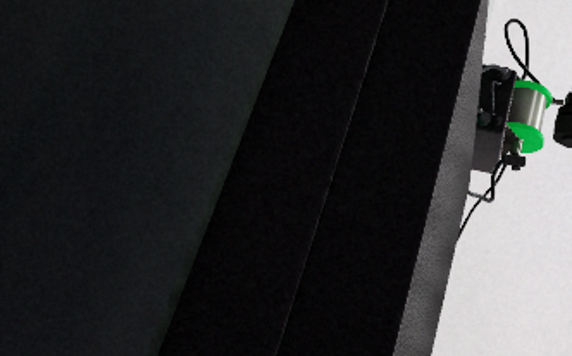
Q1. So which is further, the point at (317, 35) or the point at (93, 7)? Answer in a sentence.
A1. The point at (317, 35) is further away.

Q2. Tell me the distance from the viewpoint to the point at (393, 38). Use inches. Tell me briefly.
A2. 12.0 inches or so.

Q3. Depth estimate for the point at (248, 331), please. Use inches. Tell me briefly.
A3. 10.4 inches or so.

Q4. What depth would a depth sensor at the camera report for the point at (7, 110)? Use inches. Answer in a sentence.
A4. It's roughly 6.1 inches from the lens.

